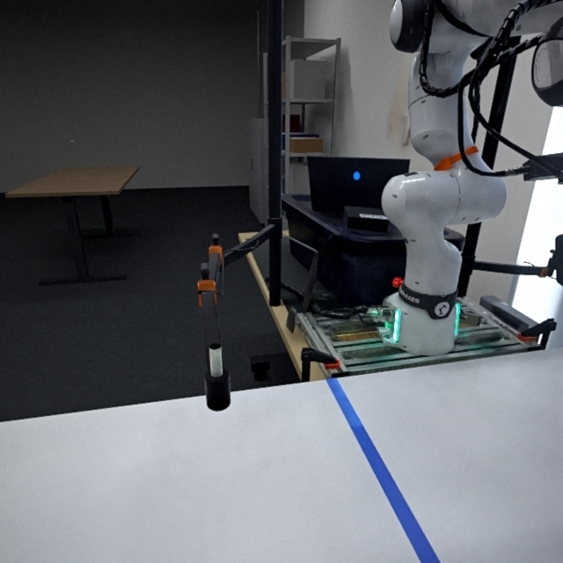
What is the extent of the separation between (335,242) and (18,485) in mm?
825

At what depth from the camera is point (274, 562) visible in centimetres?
49.0

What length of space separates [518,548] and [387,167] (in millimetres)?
969

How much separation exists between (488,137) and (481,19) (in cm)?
52.9

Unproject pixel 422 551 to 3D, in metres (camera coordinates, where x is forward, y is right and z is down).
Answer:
(0.503, 0.175, 0.334)

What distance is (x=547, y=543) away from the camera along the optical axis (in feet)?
1.686

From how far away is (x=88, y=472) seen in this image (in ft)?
2.001

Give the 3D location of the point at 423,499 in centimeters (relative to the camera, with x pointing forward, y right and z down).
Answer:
(57.1, 20.0, 30.6)

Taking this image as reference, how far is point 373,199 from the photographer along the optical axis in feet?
4.302

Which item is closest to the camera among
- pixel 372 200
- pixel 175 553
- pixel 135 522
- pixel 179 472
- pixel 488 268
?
pixel 175 553

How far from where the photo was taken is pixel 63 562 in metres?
0.488

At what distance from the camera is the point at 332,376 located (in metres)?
0.836

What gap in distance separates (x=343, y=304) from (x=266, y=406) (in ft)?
1.702

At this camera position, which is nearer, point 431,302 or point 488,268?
point 431,302

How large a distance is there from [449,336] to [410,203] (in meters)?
0.329

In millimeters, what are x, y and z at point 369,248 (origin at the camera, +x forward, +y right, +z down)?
(1037, 223, -84)

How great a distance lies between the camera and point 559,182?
47.9 centimetres

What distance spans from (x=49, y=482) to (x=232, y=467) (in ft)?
0.870

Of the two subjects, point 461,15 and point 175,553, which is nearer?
point 175,553

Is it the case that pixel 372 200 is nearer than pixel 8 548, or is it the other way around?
pixel 8 548

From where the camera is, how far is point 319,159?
1243mm

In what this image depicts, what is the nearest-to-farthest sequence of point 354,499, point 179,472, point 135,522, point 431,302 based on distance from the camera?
1. point 135,522
2. point 354,499
3. point 179,472
4. point 431,302

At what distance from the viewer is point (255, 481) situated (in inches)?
23.51
